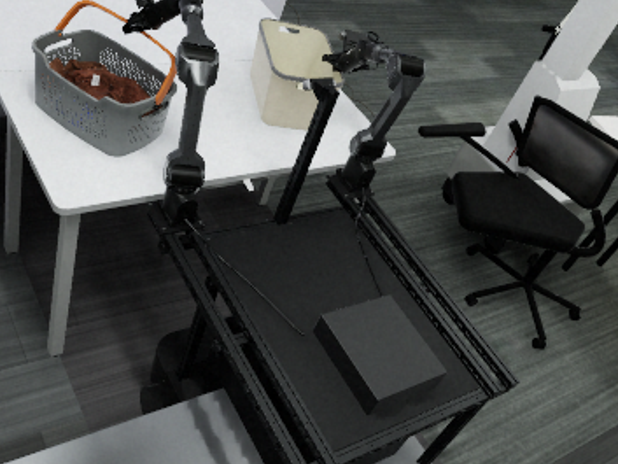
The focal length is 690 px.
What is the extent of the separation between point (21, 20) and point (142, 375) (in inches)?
49.27

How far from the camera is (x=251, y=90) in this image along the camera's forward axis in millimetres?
2425

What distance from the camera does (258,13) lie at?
2.849m

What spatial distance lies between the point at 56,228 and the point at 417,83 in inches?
61.22

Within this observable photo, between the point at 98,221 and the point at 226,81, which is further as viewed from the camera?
the point at 98,221

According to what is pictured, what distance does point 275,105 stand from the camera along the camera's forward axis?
2.245m

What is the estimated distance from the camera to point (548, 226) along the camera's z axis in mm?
2929

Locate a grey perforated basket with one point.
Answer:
(132,116)

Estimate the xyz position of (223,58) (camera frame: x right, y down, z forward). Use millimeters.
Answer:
(-312, -632, 2513)

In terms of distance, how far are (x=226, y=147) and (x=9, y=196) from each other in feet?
2.574

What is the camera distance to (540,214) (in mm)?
2974

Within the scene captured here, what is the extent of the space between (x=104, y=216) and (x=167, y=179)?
1210 mm

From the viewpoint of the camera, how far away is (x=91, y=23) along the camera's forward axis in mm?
2399

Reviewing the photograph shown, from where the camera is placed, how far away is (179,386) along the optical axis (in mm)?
2075

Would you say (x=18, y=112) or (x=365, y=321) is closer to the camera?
(x=365, y=321)

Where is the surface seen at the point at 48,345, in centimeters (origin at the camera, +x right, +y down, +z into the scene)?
(-86.3, 37.8, 227.2)

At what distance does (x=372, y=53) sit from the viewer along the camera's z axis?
6.679ft

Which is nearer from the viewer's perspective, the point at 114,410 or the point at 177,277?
the point at 114,410
